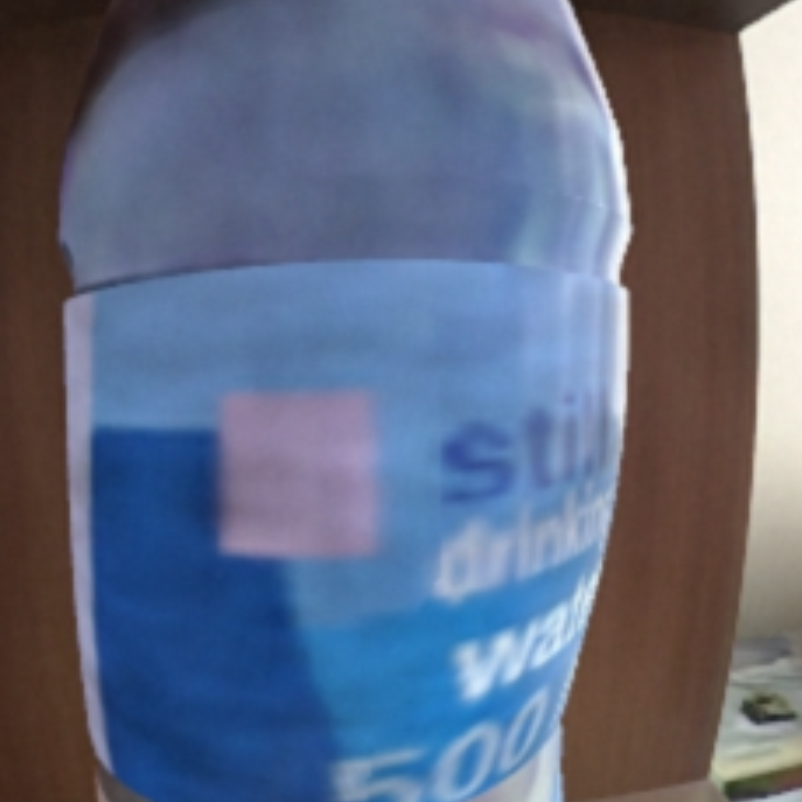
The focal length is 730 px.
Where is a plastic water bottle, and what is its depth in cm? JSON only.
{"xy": [292, 54], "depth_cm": 4.4}
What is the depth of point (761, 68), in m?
1.187
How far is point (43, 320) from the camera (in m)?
0.186
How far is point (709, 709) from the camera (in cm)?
22.4
